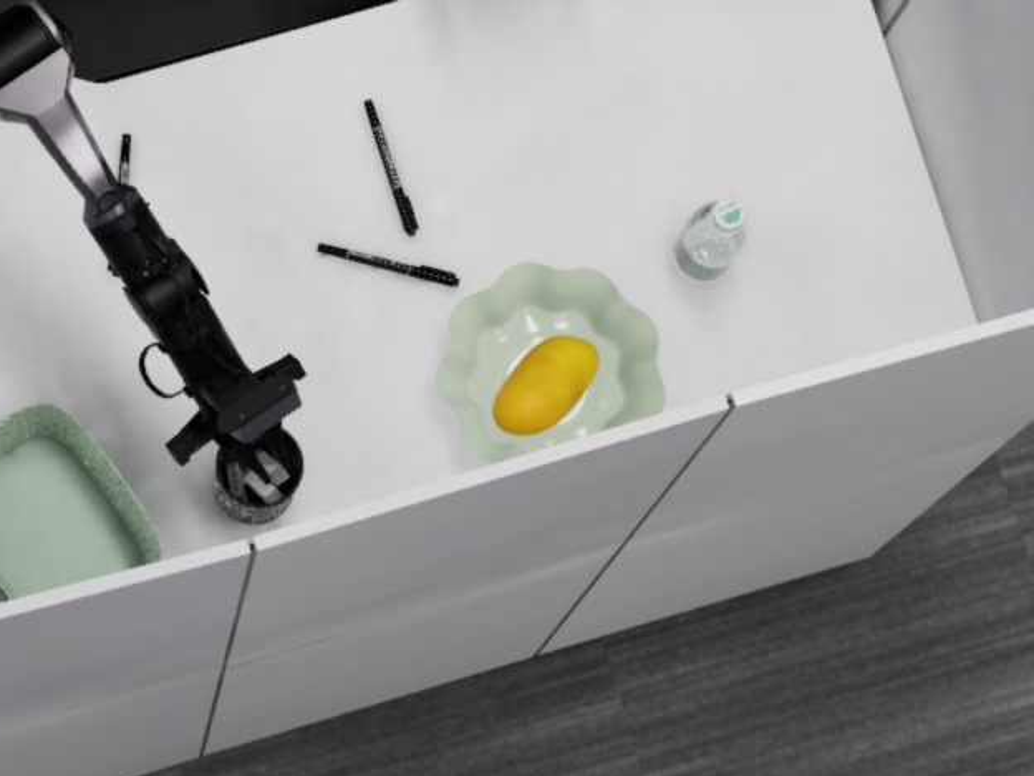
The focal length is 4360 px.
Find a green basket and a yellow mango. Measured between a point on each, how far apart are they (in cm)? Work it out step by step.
Green basket: at (20, 523), depth ≈ 420.0 cm
Yellow mango: at (539, 408), depth ≈ 418.2 cm
Offset across the image ≈ 51.0 cm
Depth offset = 420.0 - 418.2 = 1.8 cm
Distance = √(offset across the image² + depth offset²) = √(51.0² + 1.8²) = 51.0 cm
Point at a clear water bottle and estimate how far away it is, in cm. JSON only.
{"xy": [711, 262], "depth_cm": 416.6}
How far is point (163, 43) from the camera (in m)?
4.845
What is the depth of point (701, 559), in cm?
450.4
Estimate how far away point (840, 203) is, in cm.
428.1
